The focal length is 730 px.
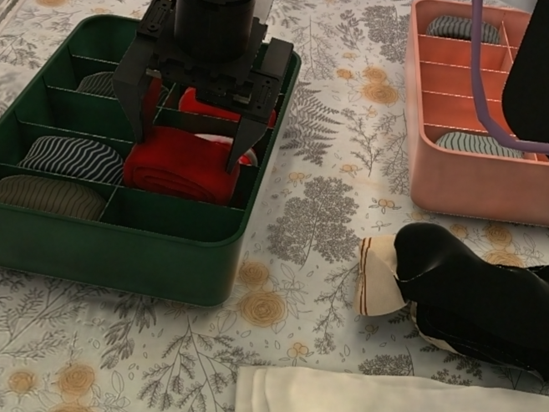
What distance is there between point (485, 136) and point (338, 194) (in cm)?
15.8

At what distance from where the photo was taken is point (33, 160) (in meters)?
0.643

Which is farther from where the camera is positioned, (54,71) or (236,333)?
(54,71)

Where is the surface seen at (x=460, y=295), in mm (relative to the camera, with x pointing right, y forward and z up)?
(148, 569, -71)

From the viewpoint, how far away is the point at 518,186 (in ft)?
2.247

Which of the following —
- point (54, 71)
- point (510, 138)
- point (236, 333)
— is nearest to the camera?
point (510, 138)

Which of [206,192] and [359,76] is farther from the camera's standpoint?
[359,76]

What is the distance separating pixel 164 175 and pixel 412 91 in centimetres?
31.5

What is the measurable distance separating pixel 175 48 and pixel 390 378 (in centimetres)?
30.7

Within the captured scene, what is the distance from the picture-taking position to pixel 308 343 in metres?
0.599

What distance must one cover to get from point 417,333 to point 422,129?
197 mm

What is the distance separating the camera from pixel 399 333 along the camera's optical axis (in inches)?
24.15

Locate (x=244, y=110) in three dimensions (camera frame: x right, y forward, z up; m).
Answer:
(-0.023, 0.563, 0.073)

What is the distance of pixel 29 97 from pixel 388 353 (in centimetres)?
40.5

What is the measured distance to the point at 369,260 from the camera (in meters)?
0.575

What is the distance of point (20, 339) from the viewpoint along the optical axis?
22.96 inches

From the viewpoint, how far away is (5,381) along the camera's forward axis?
0.555m

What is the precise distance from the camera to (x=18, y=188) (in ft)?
2.008

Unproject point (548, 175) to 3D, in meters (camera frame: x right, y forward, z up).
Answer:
(0.257, 0.670, 0.028)

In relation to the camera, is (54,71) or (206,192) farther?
(54,71)

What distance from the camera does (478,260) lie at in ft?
1.938

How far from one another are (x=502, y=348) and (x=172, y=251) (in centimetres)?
28.1

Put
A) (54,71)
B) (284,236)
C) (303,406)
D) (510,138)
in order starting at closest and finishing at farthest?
(510,138), (303,406), (284,236), (54,71)
